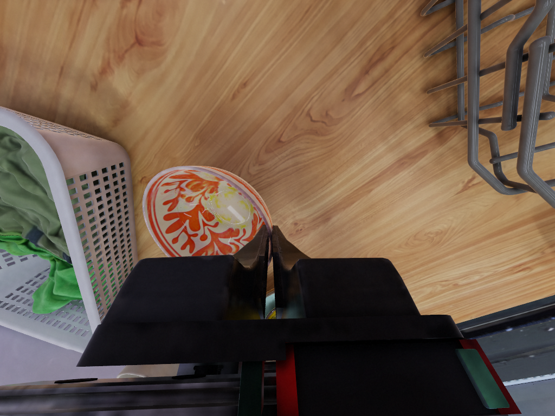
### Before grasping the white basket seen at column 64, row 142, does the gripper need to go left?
yes

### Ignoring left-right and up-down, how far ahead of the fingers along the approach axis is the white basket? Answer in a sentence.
That'd be 74 mm.

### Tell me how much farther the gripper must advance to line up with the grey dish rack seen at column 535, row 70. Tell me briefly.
15 mm.

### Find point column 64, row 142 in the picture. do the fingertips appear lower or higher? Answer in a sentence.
The fingertips are lower in the picture.

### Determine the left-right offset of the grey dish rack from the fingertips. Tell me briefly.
About 126 mm to the right.

